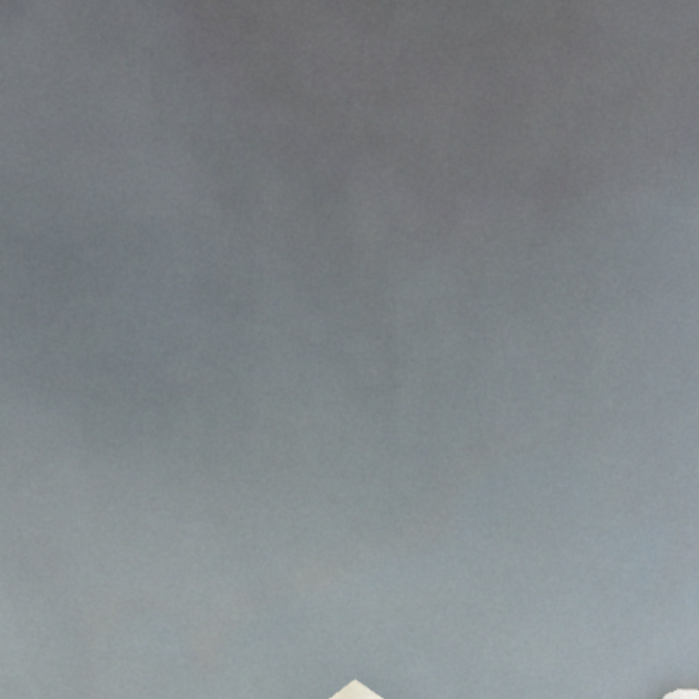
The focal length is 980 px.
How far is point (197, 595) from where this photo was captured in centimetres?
16.4

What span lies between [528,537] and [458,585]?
1.5 centimetres

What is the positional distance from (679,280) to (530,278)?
0.073ft

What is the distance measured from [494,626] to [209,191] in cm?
8.7

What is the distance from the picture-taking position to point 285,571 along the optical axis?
162 mm

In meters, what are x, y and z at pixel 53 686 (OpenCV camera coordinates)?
(-0.052, 0.059, 0.169)

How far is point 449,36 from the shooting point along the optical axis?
13.5 centimetres

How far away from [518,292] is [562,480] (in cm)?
3.3

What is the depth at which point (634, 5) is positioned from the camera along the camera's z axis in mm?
134

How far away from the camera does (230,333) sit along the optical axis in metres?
0.148

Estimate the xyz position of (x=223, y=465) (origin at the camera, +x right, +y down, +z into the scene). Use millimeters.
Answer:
(-20, 18, 156)

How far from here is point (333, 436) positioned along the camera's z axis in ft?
0.506

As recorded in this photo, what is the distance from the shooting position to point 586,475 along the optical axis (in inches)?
6.18

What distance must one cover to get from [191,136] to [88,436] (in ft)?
0.162

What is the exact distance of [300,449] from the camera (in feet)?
0.508

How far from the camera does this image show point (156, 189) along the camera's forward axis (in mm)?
141

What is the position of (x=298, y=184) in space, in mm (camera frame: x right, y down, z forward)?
(-7, -23, 141)

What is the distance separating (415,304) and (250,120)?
35mm
